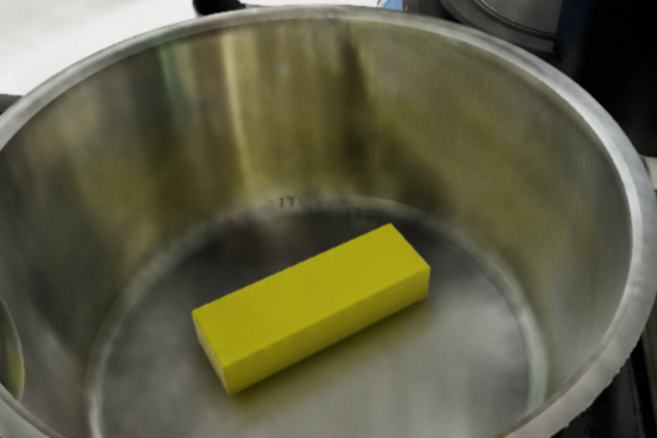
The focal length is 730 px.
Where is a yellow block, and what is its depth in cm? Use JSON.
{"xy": [261, 319], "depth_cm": 25.2}
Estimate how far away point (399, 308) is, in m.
0.28
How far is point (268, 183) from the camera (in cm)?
31.2
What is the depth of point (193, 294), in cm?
28.1
